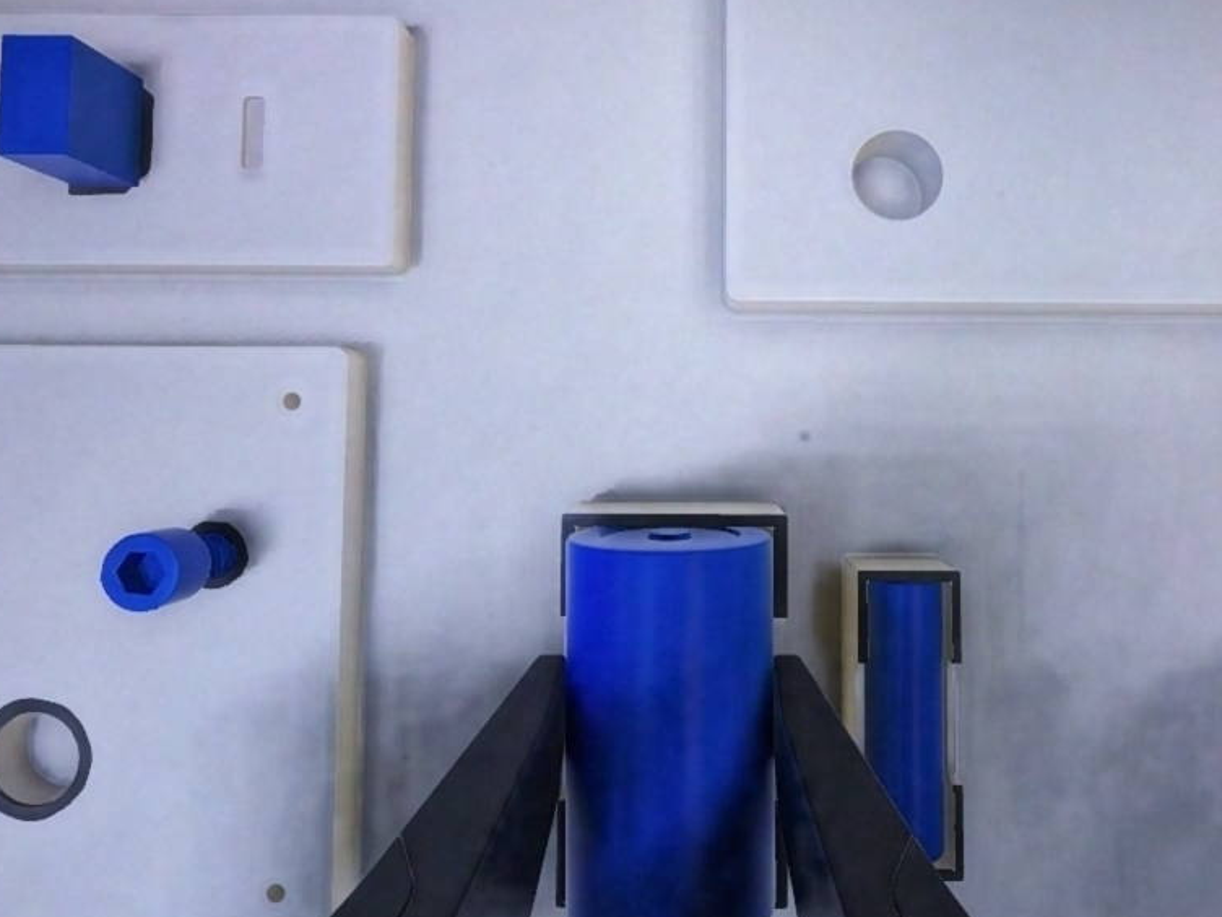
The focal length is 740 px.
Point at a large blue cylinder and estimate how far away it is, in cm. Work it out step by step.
Position in the image: (655, 675)
Opposite edges: (565, 748), (773, 748)
Apparent size = 773 - 565 = 208 px
Physical size ≈ 3.1 cm
Distance = focal length × physical size / apparent size = 740 × 3.1 / 208 = 11.0 cm
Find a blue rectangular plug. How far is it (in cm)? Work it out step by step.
Position in the image: (51, 119)
Opposite edges: (66, 183), (72, 35)
Apparent size = √((72 - 66)² + (183 - 35)²) = 148 px
Physical size ≈ 2.7 cm
Distance = focal length × physical size / apparent size = 740 × 2.7 / 148 = 13.5 cm
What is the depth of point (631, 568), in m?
0.104
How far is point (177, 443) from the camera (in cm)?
13.9
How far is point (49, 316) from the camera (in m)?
0.149
